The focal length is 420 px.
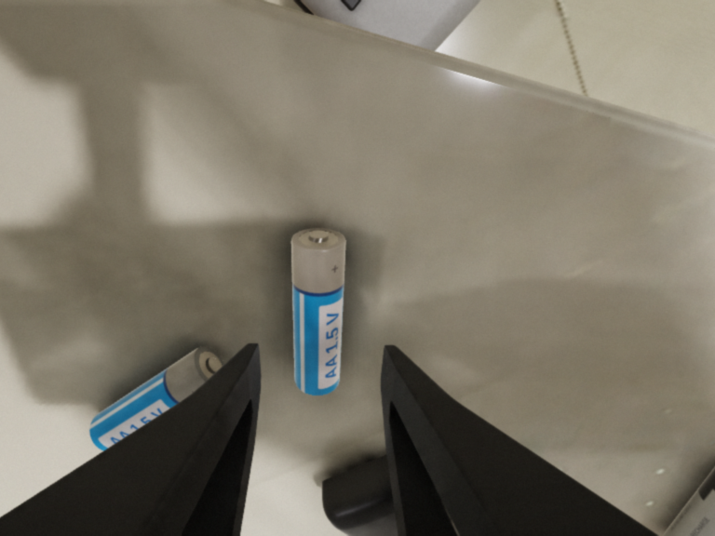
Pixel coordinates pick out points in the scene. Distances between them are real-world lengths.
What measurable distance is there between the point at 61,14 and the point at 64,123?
2.3cm

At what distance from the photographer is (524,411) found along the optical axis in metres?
0.15

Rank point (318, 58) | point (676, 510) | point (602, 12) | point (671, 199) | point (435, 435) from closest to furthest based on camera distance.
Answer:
point (435, 435) < point (318, 58) < point (671, 199) < point (676, 510) < point (602, 12)

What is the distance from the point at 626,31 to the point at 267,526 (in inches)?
40.44

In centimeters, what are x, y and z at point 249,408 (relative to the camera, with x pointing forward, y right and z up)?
(10.0, -2.6, -3.4)

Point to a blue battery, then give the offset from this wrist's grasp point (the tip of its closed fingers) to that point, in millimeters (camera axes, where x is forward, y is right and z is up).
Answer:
(315, 292), offset (-7, -1, 19)

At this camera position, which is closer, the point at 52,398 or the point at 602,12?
the point at 52,398

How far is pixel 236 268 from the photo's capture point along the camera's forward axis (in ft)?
0.39

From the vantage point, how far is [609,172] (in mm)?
113

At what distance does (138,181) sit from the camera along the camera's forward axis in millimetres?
104

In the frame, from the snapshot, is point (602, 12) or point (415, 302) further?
point (602, 12)

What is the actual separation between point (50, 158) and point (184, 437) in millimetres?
82

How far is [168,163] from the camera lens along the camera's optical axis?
102 millimetres

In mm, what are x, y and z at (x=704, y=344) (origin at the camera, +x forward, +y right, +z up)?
(145, 110, -25)

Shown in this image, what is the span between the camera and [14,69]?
89mm

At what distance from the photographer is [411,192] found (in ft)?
0.36

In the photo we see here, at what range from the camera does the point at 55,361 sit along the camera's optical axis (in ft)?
0.42

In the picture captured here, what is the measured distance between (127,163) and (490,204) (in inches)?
3.72
